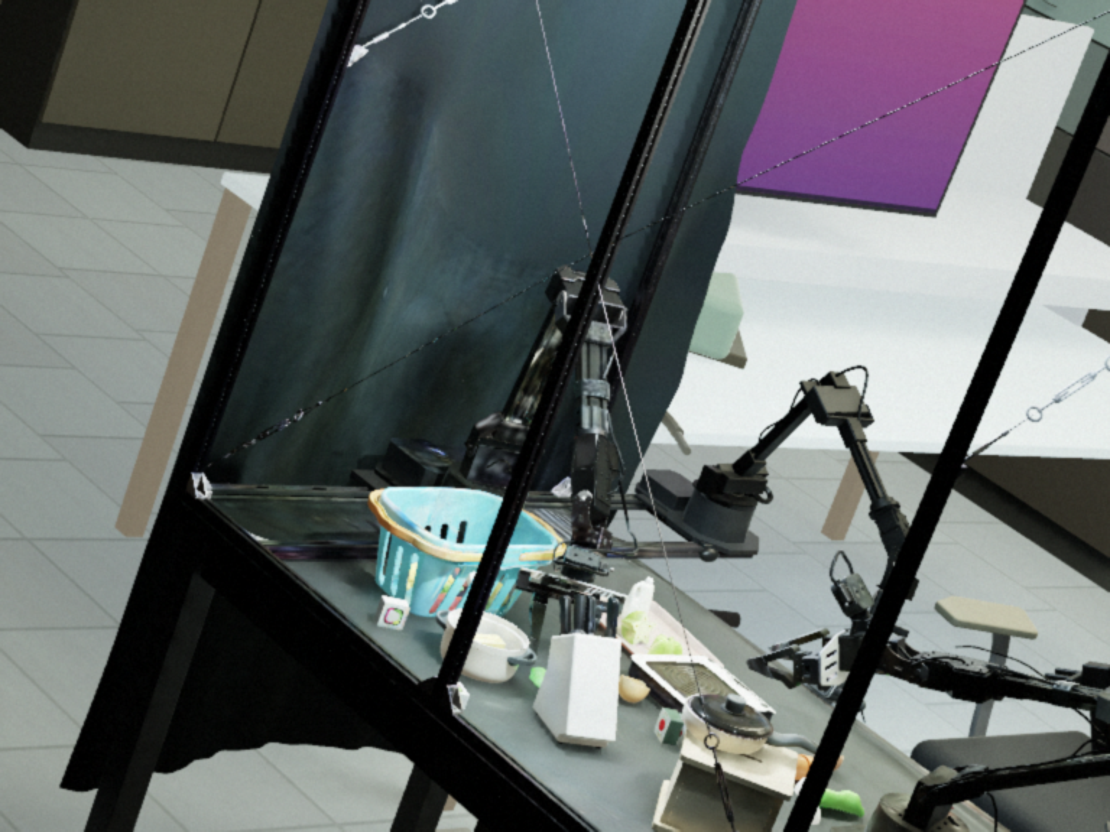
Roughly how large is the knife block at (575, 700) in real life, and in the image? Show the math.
Physical size ~ 14.3 cm
Opposite edges: (572, 743), (580, 634)
Size in the image = sqrt((580 - 572)**2 + (743 - 634)**2) = 109 px
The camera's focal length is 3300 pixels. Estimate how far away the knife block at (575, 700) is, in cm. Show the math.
Distance = focal length * physical size / size in the image = 3300 * 14.3 / 109 = 432.9 cm
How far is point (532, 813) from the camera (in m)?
4.11
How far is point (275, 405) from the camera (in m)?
4.72
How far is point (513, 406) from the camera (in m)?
4.77
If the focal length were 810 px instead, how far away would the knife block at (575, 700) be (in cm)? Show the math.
Distance = focal length * physical size / size in the image = 810 * 14.3 / 109 = 106.3 cm
